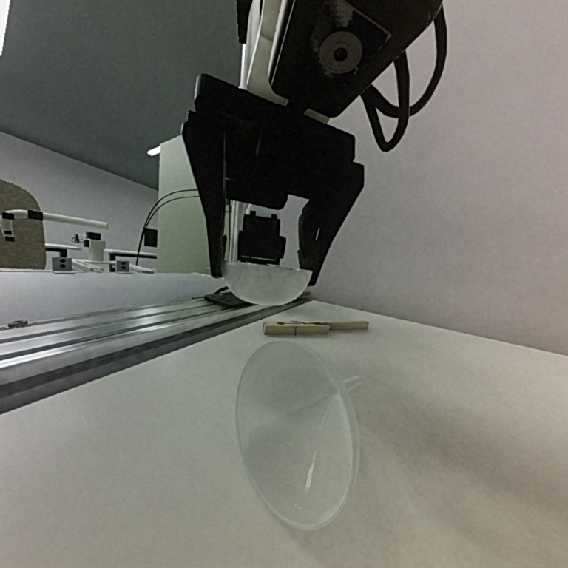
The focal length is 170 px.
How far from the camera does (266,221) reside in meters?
0.31

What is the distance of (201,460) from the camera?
0.08 m

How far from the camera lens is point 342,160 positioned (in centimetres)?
11.0

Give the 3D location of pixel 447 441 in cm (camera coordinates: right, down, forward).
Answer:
(9.7, 9.3, 10.2)

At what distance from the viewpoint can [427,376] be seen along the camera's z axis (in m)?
0.17

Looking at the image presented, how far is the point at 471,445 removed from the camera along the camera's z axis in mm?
101

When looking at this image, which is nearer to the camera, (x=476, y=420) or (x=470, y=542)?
(x=470, y=542)

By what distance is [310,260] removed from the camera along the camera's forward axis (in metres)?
0.13

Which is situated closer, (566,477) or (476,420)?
(566,477)

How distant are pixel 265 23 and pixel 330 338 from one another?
0.25 m

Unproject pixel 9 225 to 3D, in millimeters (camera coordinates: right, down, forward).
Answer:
(-850, -180, 533)

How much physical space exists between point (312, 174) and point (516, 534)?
0.634ft

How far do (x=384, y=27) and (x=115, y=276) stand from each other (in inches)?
26.05

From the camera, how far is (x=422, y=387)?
149mm

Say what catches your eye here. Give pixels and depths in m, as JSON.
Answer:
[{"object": "whitish bowl", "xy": [288, 281], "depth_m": 0.098}, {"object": "wooden test tube clamp", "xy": [288, 328], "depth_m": 0.224}, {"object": "clear funnel", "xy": [281, 430], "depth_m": 0.089}]

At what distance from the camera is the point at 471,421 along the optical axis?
4.69 inches

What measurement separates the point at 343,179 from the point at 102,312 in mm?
274

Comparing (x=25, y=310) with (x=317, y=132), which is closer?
(x=317, y=132)
